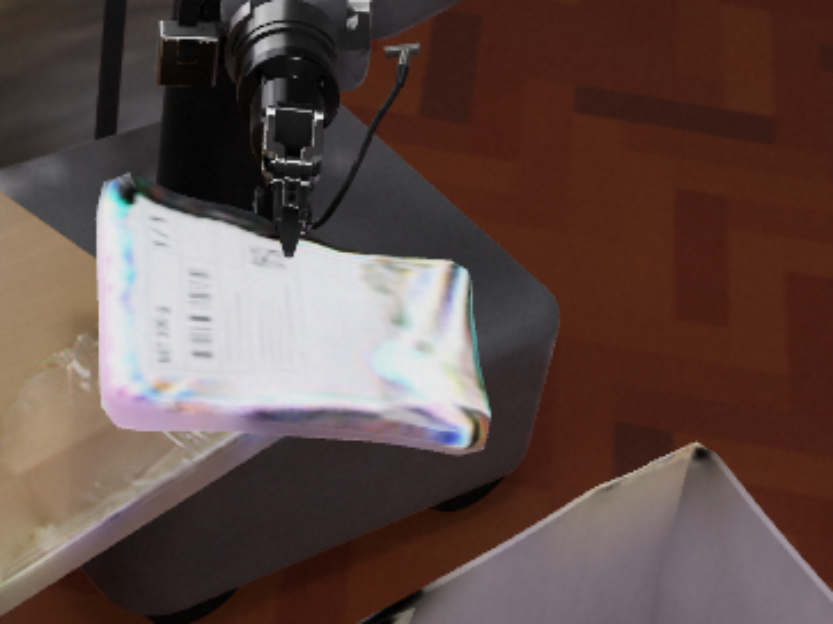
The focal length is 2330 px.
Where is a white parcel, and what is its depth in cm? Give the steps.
Location: (191, 303)
Edges: (99, 299), (474, 326)
Apparent size = √((474 - 99)² + (326 - 299)²) = 376 px
Real size ≈ 23.0 cm
Depth = focal length · real size / apparent size = 2330 · 23.0 / 376 = 142.5 cm
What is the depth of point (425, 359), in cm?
139.1
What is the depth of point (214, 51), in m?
1.598
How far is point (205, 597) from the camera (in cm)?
224.8
